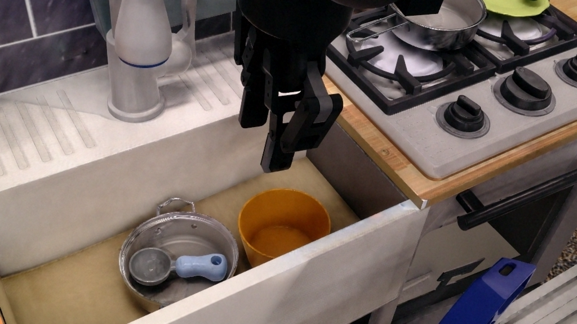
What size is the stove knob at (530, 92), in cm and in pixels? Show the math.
True size: about 4.7 cm
Endpoints: (506, 77), (549, 105)
Apparent size = sqrt((549 - 506)^2 + (105 - 77)^2) = 51 px
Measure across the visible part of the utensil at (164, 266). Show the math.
True size: about 8.4 cm
Endpoints: (129, 266), (227, 266)
Apparent size = 227 - 129 = 98 px
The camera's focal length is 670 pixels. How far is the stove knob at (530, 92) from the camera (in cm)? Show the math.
Depth = focal length * true size / apparent size = 670 * 4.7 / 51 = 61.7 cm
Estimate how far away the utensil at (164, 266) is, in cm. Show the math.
Depth = focal length * true size / apparent size = 670 * 8.4 / 98 = 57.4 cm
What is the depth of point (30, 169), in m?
0.537
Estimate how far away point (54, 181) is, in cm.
54.1
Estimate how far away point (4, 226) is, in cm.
54.5
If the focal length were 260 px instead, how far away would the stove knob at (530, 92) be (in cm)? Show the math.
Depth = focal length * true size / apparent size = 260 * 4.7 / 51 = 24.0 cm
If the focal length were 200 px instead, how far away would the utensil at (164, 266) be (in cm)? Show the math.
Depth = focal length * true size / apparent size = 200 * 8.4 / 98 = 17.1 cm
